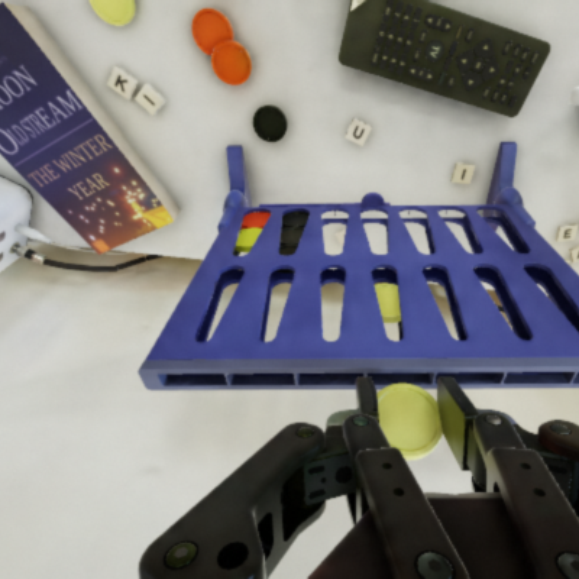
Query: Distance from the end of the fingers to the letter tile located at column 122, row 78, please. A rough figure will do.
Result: 14 in.
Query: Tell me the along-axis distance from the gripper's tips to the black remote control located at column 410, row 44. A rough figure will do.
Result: 6 in.
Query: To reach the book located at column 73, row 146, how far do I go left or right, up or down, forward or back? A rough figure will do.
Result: Left by 11 in, up by 6 in, forward by 7 in.
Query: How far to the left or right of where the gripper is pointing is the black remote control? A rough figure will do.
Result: Right by 1 in.
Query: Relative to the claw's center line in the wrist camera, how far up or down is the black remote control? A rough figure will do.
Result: Up by 9 in.
